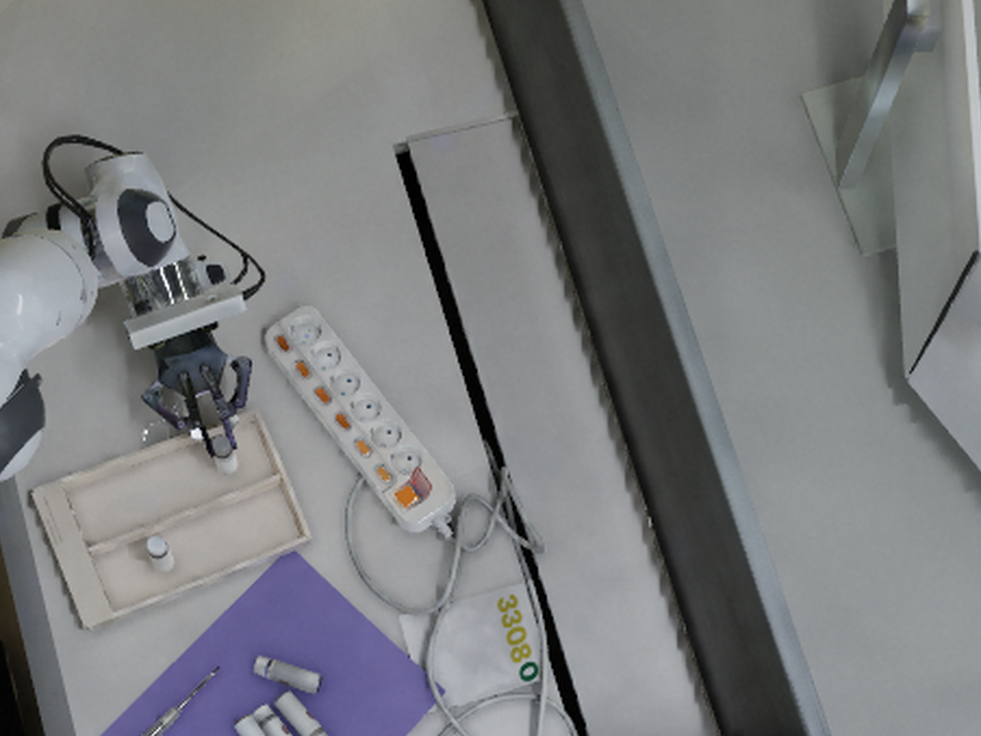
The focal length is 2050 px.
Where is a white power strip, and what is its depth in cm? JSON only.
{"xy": [326, 381], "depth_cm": 245.4}
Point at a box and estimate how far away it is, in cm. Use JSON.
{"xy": [166, 502], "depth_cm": 243.9}
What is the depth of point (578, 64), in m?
2.219
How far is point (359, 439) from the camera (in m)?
2.435
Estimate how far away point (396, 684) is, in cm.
238.8
